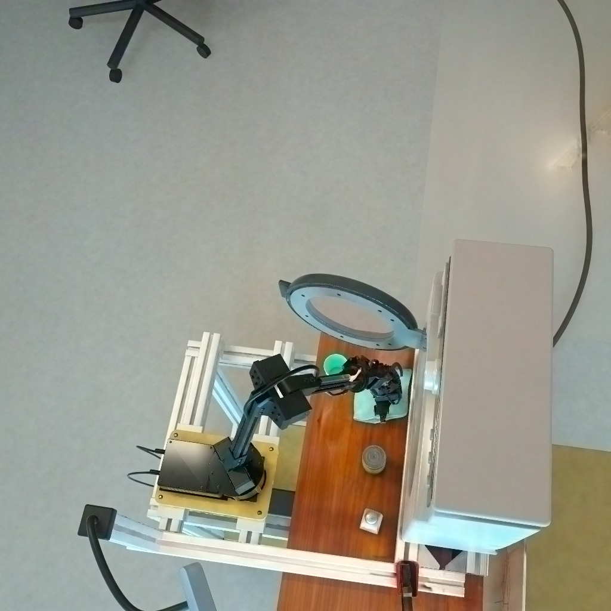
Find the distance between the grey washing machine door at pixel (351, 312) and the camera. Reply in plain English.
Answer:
Estimated at 1.23 meters.
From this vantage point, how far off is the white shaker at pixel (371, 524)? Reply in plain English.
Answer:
1.25 meters or so.
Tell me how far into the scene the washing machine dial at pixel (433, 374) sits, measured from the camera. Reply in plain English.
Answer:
About 0.95 meters.
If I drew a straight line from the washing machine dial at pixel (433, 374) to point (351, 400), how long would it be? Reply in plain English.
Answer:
Approximately 0.48 meters.
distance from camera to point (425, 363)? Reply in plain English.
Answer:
Estimated at 1.27 meters.
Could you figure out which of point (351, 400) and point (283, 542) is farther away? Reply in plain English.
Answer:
Point (283, 542).
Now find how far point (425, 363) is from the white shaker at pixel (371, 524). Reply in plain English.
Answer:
Looks like 0.31 meters.
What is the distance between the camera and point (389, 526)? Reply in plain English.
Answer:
1.30 meters.
